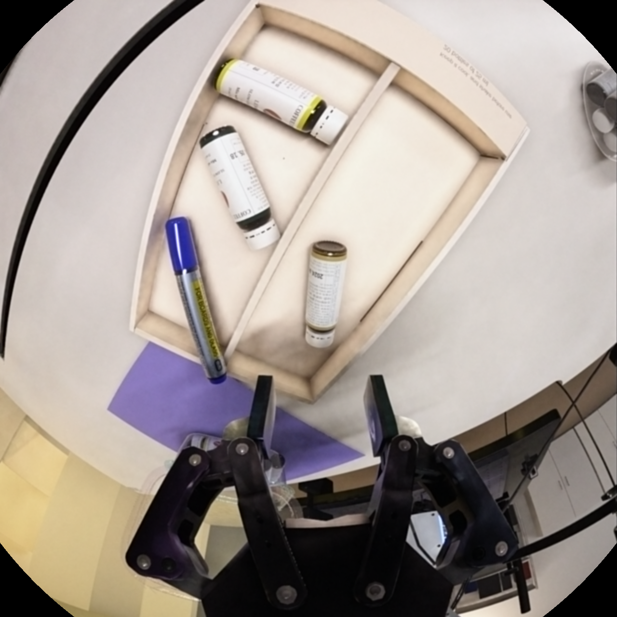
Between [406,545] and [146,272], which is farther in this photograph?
[146,272]

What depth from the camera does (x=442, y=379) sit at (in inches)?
10.27

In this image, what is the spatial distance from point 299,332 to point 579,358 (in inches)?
16.96

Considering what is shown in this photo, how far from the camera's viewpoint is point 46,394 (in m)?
0.342

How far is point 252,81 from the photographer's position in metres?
0.103

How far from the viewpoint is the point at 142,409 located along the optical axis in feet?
1.014

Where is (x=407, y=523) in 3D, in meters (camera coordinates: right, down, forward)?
(0.032, 0.069, 0.062)

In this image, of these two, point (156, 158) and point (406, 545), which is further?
point (156, 158)

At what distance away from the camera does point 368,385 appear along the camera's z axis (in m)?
0.128

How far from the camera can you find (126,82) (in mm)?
109

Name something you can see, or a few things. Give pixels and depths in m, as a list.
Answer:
- white bottle (321, 274): 0.166 m
- marker (208, 337): 0.184 m

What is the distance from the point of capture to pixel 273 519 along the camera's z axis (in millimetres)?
66

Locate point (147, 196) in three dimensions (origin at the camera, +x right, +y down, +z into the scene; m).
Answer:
(-0.119, -0.083, 0.161)

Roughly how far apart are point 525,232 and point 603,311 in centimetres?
24.0

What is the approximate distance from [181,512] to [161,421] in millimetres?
317

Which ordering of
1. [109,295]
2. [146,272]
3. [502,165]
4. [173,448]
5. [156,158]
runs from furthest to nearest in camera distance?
[173,448], [109,295], [146,272], [156,158], [502,165]

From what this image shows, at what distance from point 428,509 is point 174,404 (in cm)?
52.7

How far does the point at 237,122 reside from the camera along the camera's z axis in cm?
13.4
